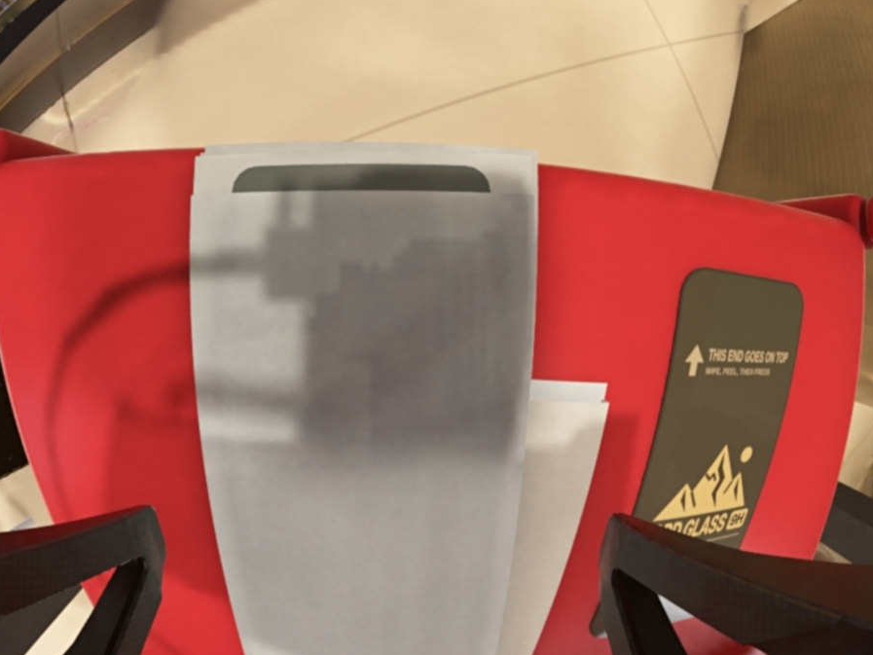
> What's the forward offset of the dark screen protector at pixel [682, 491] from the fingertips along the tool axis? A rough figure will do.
2 inches.
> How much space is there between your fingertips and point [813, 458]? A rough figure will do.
8 inches.
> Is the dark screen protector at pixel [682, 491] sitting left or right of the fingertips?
Right.
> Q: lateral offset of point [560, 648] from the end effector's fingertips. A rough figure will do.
3 inches right.
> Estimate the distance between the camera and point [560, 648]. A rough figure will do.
5 inches.
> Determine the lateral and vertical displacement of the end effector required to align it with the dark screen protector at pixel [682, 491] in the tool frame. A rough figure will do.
4 inches right and 1 inch down.
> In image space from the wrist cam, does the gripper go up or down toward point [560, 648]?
Down.
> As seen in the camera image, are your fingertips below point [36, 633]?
No.
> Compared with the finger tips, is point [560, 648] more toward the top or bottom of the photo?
Point [560, 648] is nearer the bottom of the photo than the finger tips.
